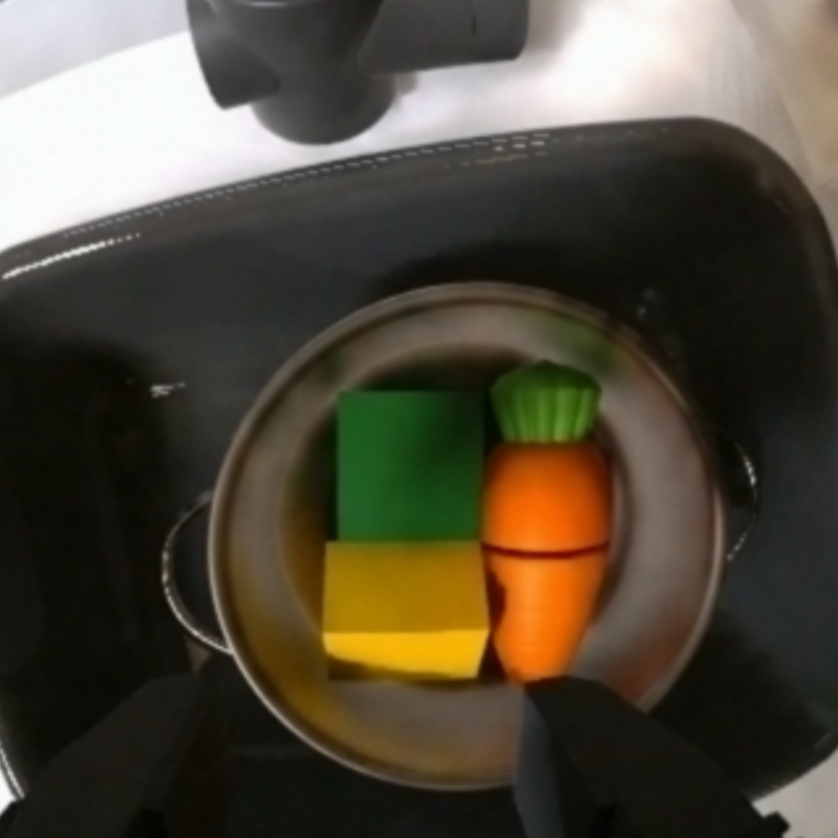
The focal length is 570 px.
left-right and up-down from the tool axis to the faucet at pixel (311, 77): Left by 0.012 m; up by 0.114 m.
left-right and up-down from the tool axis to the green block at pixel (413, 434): Right by 0.010 m; up by 0.044 m.
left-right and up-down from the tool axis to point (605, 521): Right by 0.059 m; up by 0.021 m.
